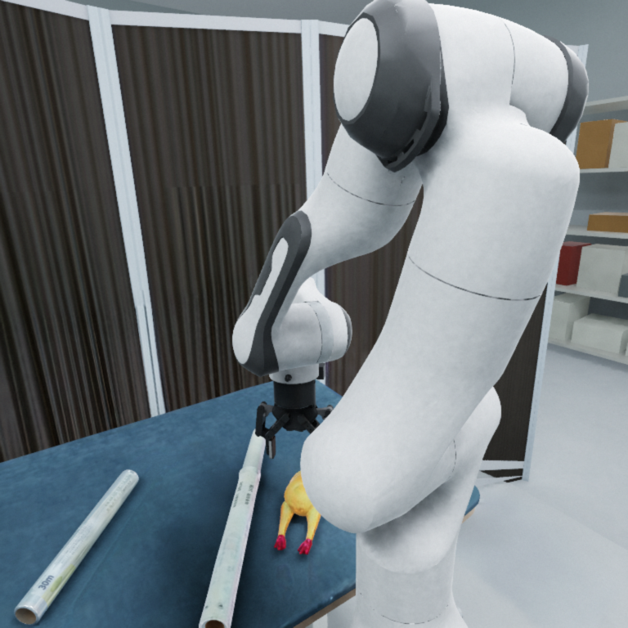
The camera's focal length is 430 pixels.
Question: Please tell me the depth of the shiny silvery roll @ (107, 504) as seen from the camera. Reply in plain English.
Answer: The shiny silvery roll @ (107, 504) is at a depth of 80.2 cm.

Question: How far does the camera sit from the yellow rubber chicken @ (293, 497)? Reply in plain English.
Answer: From the viewpoint of this photo, the yellow rubber chicken @ (293, 497) is 77.7 cm away.

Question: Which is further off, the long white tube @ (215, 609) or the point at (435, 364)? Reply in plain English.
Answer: Ranking the long white tube @ (215, 609) and the point at (435, 364) by depth, the farther comes out as the long white tube @ (215, 609).

